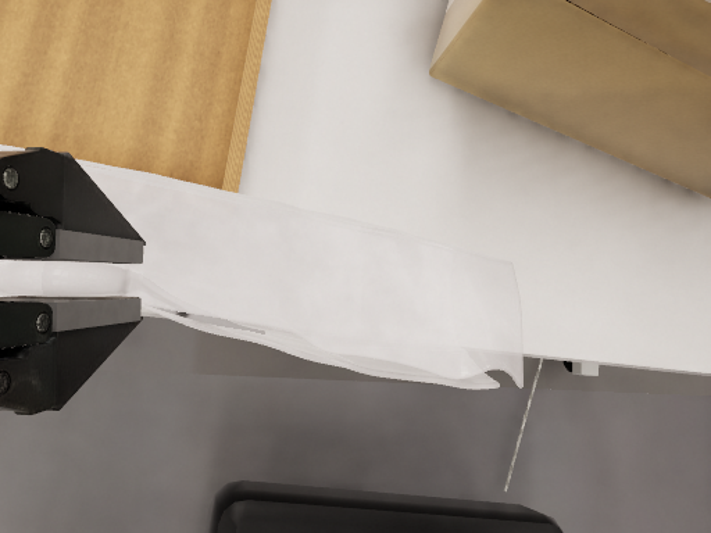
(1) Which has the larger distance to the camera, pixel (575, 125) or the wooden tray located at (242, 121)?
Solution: Pixel (575, 125).
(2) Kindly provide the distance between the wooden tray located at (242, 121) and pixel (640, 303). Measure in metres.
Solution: 0.27 metres.
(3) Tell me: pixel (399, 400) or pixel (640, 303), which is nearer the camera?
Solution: Pixel (640, 303).
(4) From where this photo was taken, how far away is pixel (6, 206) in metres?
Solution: 0.12 metres.
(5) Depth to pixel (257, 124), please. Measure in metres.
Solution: 0.34 metres.
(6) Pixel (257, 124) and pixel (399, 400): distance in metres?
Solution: 0.89 metres.
